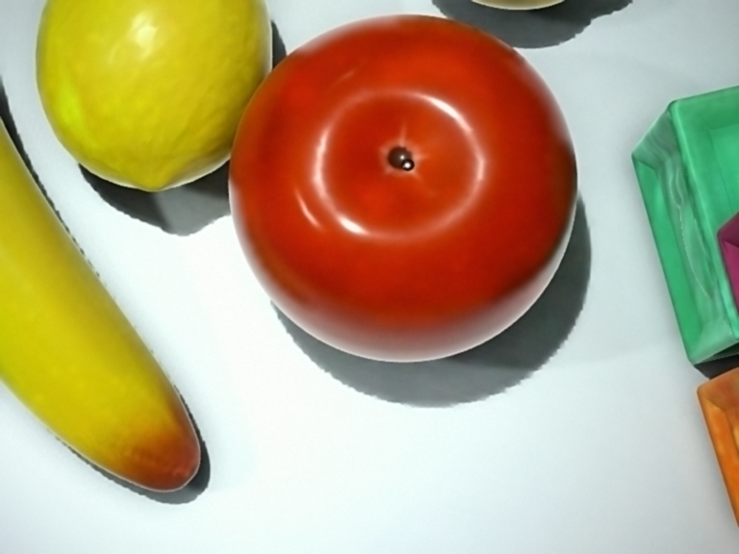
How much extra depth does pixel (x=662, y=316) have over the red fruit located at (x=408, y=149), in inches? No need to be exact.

3

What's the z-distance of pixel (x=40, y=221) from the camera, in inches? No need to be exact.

18

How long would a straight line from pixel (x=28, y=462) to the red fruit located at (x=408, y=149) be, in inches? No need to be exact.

5

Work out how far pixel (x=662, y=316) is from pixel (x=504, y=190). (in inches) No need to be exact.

3

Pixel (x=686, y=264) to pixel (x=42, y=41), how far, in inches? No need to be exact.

6

